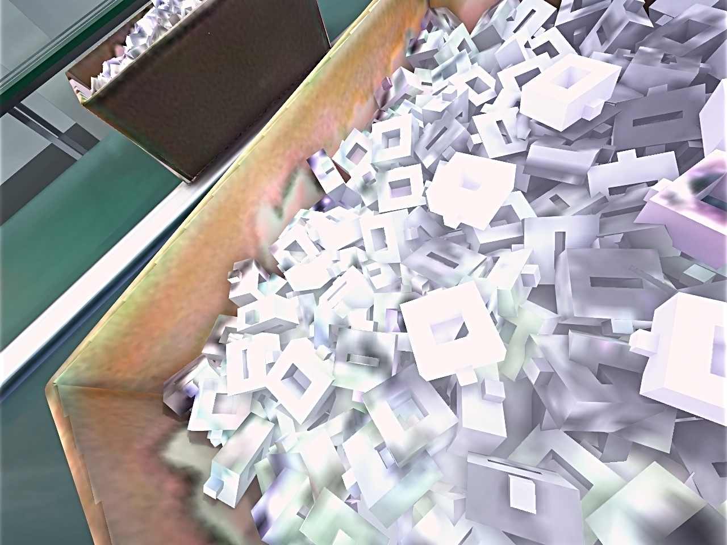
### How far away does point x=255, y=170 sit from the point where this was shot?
97 mm

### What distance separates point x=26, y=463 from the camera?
173 mm

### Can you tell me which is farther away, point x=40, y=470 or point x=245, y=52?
point x=245, y=52

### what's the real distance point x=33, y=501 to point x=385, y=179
254 mm

